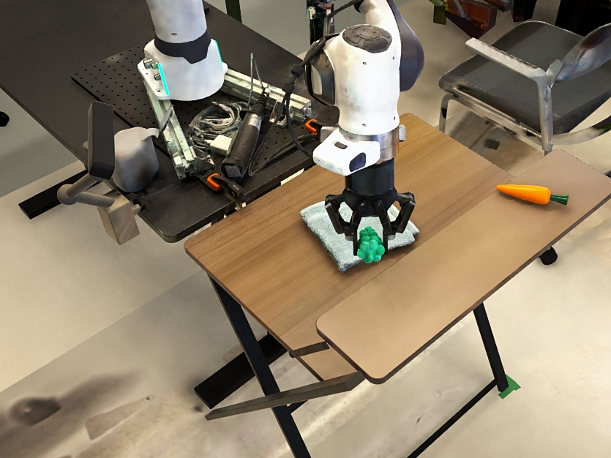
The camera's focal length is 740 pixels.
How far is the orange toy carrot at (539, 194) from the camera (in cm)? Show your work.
Real span ≈ 12.7 cm
Edge pixels: (496, 186), (567, 200)
Span in pixels = sqrt((567 - 496)^2 + (200 - 186)^2) = 72 px
Distance from the camera = focal length * real span / span in pixels = 740 * 12.7 / 72 = 130.5 cm
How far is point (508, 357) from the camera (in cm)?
209.7
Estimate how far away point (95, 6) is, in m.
2.069
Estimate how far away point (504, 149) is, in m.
2.752
